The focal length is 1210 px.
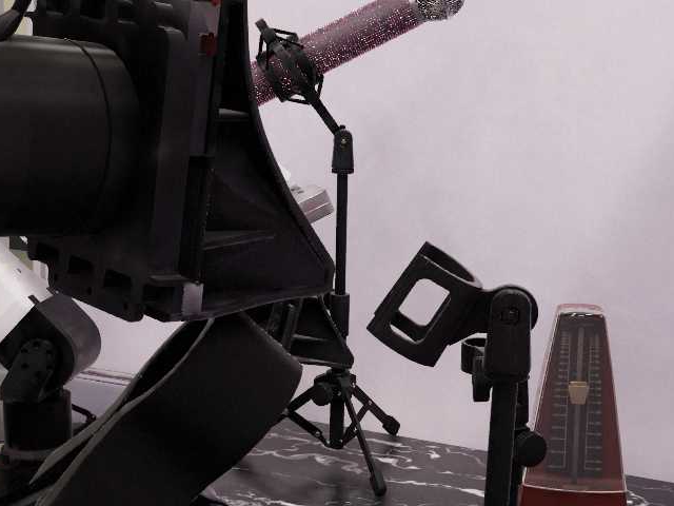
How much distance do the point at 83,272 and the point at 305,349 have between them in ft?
2.470

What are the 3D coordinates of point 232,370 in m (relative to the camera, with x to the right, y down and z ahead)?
(-0.034, 0.039, 0.398)

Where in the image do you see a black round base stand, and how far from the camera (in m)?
(506, 318), 0.552 m

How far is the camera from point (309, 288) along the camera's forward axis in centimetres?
42.2

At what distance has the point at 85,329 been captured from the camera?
111.5 centimetres

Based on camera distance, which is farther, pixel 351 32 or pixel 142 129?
pixel 351 32

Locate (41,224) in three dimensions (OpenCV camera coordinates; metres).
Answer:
(-0.081, -0.008, 0.334)

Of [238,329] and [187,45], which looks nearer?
[187,45]

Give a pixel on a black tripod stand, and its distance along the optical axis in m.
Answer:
(343, 147), 1.105 m

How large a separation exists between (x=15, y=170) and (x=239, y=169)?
91mm

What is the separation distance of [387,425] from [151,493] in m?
0.839

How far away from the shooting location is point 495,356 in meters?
0.553

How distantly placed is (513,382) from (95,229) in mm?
263

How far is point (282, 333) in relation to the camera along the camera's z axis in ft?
3.567

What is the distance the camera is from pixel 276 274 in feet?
1.348

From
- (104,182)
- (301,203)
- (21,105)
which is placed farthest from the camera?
(301,203)

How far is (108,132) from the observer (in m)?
0.331

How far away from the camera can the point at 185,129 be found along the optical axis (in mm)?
337

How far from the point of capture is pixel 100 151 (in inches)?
12.98
